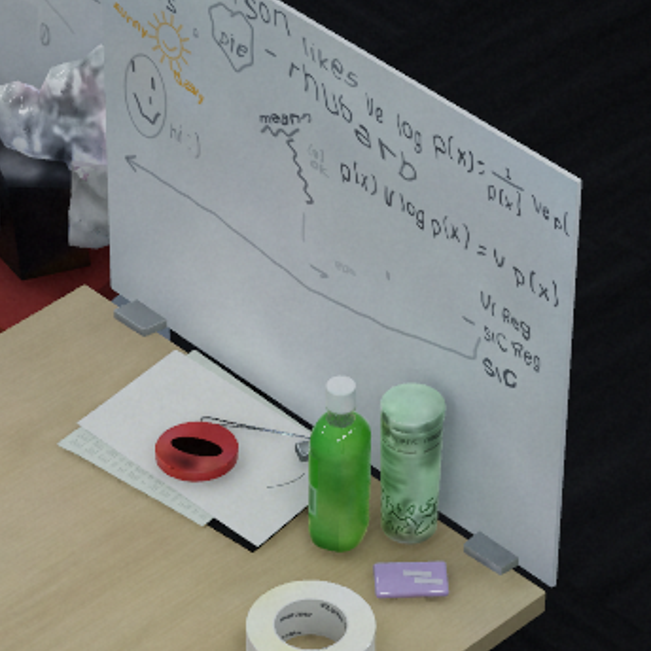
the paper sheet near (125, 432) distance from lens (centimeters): 413
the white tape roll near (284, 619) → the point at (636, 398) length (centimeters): 163
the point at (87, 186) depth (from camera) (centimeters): 450
